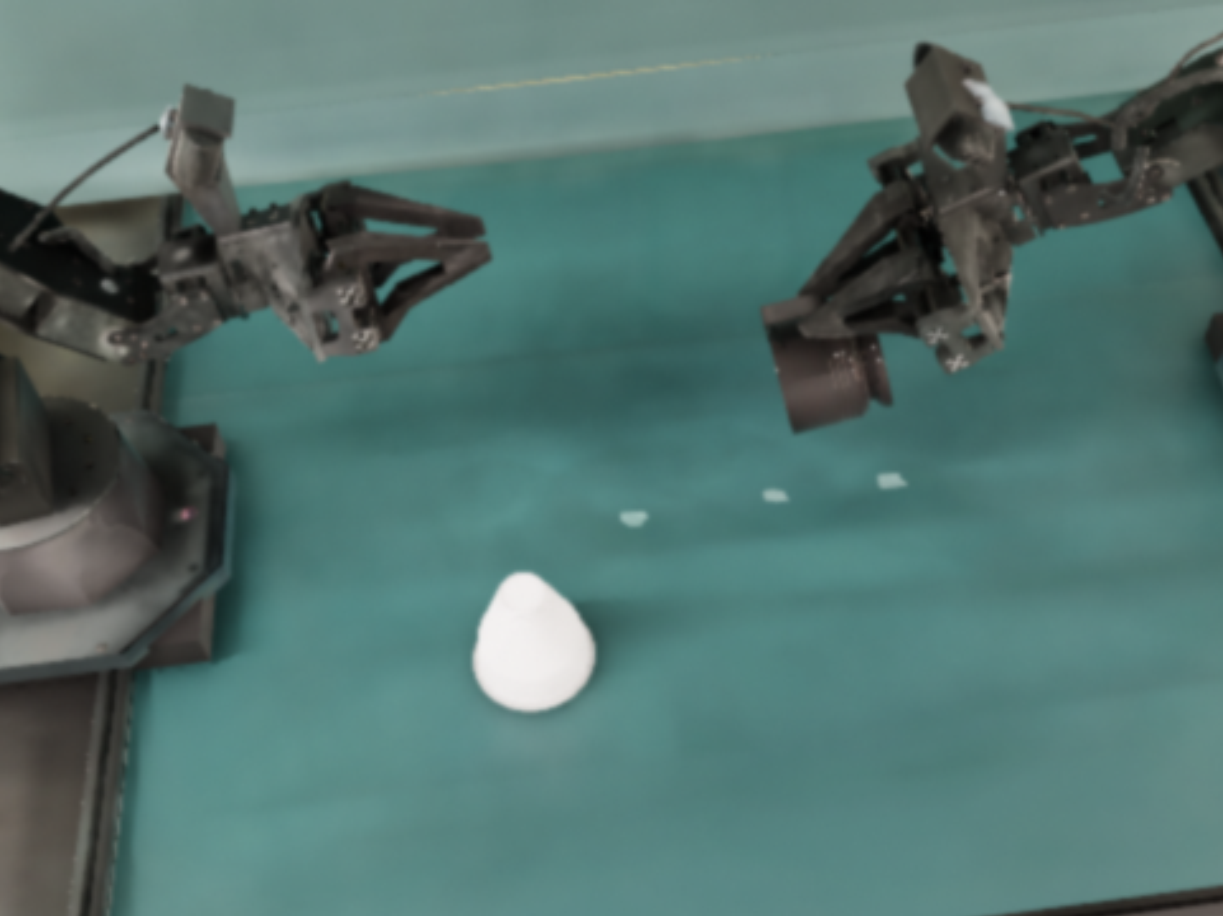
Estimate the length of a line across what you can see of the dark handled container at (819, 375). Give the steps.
Real size ≈ 6.6 cm
Endpoints: (776, 371), (879, 344)
Apparent size = √((879 - 776)² + (371 - 344)²) = 106 px
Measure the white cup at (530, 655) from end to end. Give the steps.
Real size ≈ 8.3 cm
Endpoints: (506, 706), (561, 595)
Apparent size = √((561 - 506)² + (706 - 595)²) = 124 px
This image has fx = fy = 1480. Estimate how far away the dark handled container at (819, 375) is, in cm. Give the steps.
Depth = focal length × real size / apparent size = 1480 × 6.6 / 106 = 92.2 cm
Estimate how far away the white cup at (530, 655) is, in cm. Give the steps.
Depth = focal length × real size / apparent size = 1480 × 8.3 / 124 = 99.1 cm
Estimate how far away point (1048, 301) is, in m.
1.16
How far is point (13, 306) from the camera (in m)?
0.83
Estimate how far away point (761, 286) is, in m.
1.19
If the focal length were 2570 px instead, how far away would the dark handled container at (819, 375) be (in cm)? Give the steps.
Depth = focal length × real size / apparent size = 2570 × 6.6 / 106 = 160.0 cm
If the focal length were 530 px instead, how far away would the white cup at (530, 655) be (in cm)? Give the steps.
Depth = focal length × real size / apparent size = 530 × 8.3 / 124 = 35.5 cm
